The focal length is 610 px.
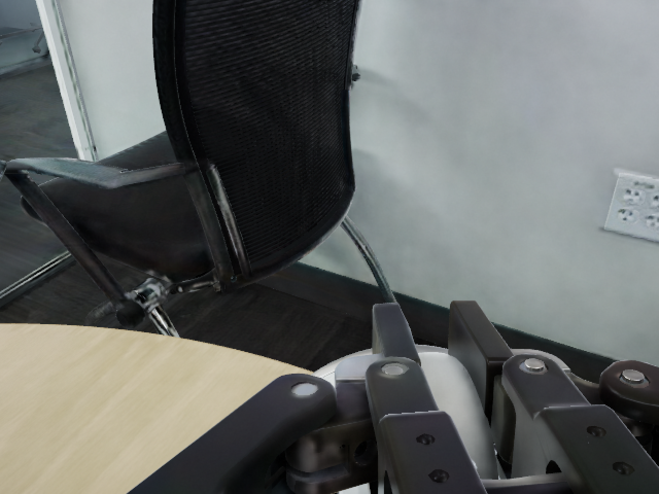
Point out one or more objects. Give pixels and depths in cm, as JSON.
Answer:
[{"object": "chair", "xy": [215, 201], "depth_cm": 84.8}]

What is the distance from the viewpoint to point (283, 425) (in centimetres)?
10.7

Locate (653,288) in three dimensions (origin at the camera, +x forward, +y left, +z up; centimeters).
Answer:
(112.4, -60.6, -7.8)

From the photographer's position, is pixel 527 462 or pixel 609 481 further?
pixel 527 462

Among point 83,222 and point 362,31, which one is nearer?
point 83,222

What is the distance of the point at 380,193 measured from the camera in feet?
4.359

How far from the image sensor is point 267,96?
32.85 inches

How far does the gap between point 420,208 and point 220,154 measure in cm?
58.5

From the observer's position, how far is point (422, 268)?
1.372 metres

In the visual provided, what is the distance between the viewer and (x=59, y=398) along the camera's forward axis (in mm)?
329

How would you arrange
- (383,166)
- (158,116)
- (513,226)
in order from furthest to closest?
1. (158,116)
2. (383,166)
3. (513,226)

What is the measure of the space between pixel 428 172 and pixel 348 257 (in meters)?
0.330

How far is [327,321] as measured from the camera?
154.0 cm

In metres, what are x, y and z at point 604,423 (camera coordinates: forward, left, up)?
(0.096, -0.044, -0.028)

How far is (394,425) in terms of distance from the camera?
0.097 metres

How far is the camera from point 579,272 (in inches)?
46.59

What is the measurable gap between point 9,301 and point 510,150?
1.331m

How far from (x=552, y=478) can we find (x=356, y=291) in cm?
141.3
